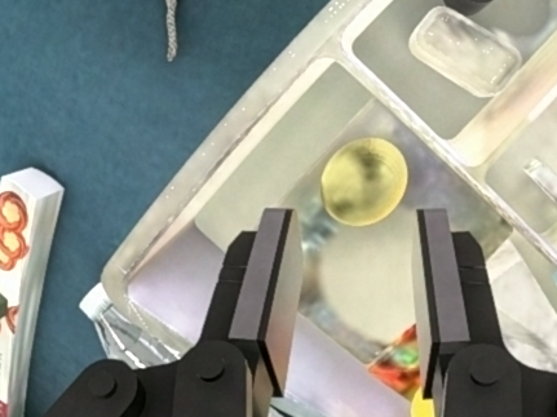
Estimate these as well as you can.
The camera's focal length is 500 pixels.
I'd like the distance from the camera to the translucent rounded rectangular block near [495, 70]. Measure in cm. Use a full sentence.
The translucent rounded rectangular block near [495, 70] is at a depth of 12.4 cm.
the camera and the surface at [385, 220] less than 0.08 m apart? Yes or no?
no
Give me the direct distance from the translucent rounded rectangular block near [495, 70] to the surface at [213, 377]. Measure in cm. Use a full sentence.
The actual distance between the translucent rounded rectangular block near [495, 70] and the surface at [213, 377] is close to 10.6 cm.
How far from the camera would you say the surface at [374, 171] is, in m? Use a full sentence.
The camera sees the surface at [374, 171] at a depth of 0.120 m.
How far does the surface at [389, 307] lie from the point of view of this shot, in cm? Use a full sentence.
The camera is separated from the surface at [389, 307] by 15.1 cm.
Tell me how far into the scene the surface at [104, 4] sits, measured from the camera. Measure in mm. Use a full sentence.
From the lens, the surface at [104, 4] is about 353 mm away.
